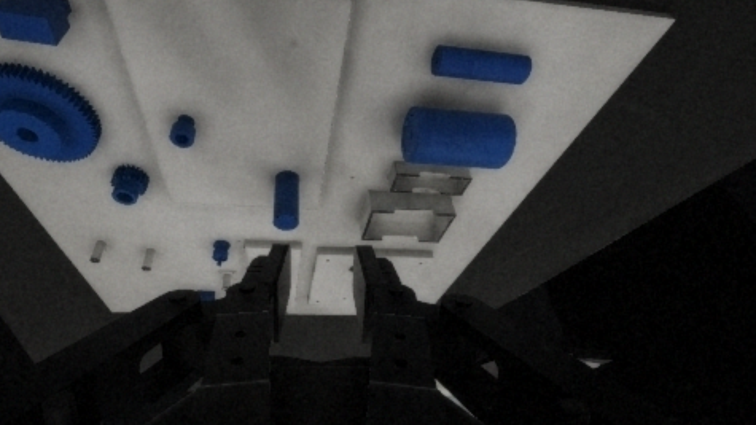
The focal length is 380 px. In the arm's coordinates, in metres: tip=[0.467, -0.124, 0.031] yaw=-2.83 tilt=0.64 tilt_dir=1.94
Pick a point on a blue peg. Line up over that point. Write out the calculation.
Blue peg: pixel (290, 179)
Spot straight below the gripper: (316, 110)
Gap right in the picture: about -0.018 m
Gap up in the picture: about -0.049 m
Picture right, in the arm's axes = (cos(yaw), sin(yaw)) = (cos(-2.83), sin(-2.83)) = (-0.952, -0.307)
Picture up, in the arm's axes = (-sin(yaw), cos(yaw)) = (0.307, -0.952)
Move = gap right * picture right + gap up * picture up = -0.018 * (-0.952, -0.307) + (-0.049) * (0.307, -0.952) = (0.002, 0.052) m
New position = tip + move = (0.467, -0.124) + (0.002, 0.052) = (0.469, -0.072) m
Length of the move = sqrt(0.002^2 + 0.052^2) = 0.052 m
Lined up before the move (within 0.02 m)? 0.052 >= 0.02, so no
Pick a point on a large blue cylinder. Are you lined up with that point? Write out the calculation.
Large blue cylinder: pixel (454, 140)
Spot straight below the gripper: (316, 110)
Gap right in the picture: about 0.077 m
Gap up in the picture: about -0.009 m
Picture right, in the arm's axes = (cos(yaw), sin(yaw)) = (cos(-2.83), sin(-2.83)) = (-0.952, -0.307)
Picture up, in the arm's axes = (-sin(yaw), cos(yaw)) = (0.307, -0.952)
Move = gap right * picture right + gap up * picture up = 0.077 * (-0.952, -0.307) + (-0.009) * (0.307, -0.952) = (-0.076, -0.015) m
New position = tip + move = (0.467, -0.124) + (-0.076, -0.015) = (0.391, -0.139) m
Length of the move = sqrt((-0.076)^2 + (-0.015)^2) = 0.077 m
Lined up (within 0.02 m)? 0.077 >= 0.02, so no
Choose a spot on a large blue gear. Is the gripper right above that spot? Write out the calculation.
Large blue gear: pixel (16, 110)
Spot straight below the gripper: (316, 110)
Gap right in the picture: about -0.155 m
Gap up in the picture: about 0.007 m
Picture right, in the arm's axes = (cos(yaw), sin(yaw)) = (cos(-2.83), sin(-2.83)) = (-0.952, -0.307)
Picture up, in the arm's axes = (-sin(yaw), cos(yaw)) = (0.307, -0.952)
Move = gap right * picture right + gap up * picture up = -0.155 * (-0.952, -0.307) + 0.007 * (0.307, -0.952) = (0.150, 0.041) m
New position = tip + move = (0.467, -0.124) + (0.150, 0.041) = (0.617, -0.083) m
Length of the move = sqrt(0.150^2 + 0.041^2) = 0.156 m
Lined up (within 0.02 m)? 0.156 >= 0.02, so no
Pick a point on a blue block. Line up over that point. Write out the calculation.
Blue block: pixel (50, 10)
Spot straight below the gripper: (316, 110)
Gap right in the picture: about -0.111 m
Gap up in the picture: about 0.058 m
Picture right, in the arm's axes = (cos(yaw), sin(yaw)) = (cos(-2.83), sin(-2.83)) = (-0.952, -0.307)
Picture up, in the arm's axes = (-sin(yaw), cos(yaw)) = (0.307, -0.952)
Move = gap right * picture right + gap up * picture up = -0.111 * (-0.952, -0.307) + 0.058 * (0.307, -0.952) = (0.123, -0.021) m
New position = tip + move = (0.467, -0.124) + (0.123, -0.021) = (0.590, -0.145) m
Length of the move = sqrt(0.123^2 + (-0.021)^2) = 0.125 m
Lined up before the move (within 0.02 m)? 0.125 >= 0.02, so no
